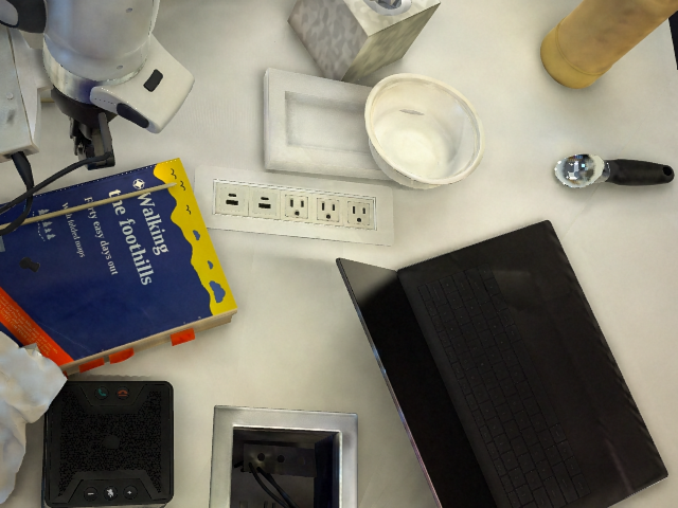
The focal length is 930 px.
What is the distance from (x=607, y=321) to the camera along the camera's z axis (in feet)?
3.851

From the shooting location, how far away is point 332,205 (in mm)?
1108

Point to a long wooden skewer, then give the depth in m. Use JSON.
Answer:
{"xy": [141, 193], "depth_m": 0.992}

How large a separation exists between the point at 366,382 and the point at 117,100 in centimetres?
43.6

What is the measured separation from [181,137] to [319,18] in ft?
0.713

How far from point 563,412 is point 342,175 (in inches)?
15.14

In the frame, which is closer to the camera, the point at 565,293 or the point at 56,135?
the point at 56,135

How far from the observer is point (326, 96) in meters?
1.125

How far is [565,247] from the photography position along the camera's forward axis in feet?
3.905

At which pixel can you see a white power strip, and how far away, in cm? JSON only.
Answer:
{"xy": [278, 207], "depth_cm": 108.6}

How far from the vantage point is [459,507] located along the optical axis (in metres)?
0.888

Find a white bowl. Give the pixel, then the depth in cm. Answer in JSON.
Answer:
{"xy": [402, 132], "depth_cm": 114.1}

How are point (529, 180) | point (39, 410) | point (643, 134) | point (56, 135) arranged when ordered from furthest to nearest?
point (643, 134), point (529, 180), point (56, 135), point (39, 410)

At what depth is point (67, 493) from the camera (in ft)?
2.809

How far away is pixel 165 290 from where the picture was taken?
96.9cm

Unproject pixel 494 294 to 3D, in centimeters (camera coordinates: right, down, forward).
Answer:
(18.7, 4.9, 112.1)

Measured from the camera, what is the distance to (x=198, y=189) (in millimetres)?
1063

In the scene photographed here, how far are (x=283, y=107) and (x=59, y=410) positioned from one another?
0.439m

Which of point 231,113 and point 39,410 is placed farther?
point 231,113

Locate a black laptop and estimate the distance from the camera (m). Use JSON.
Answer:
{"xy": [521, 385], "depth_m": 1.092}

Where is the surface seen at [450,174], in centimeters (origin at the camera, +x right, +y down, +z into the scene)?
(13.6, -9.7, 112.9)
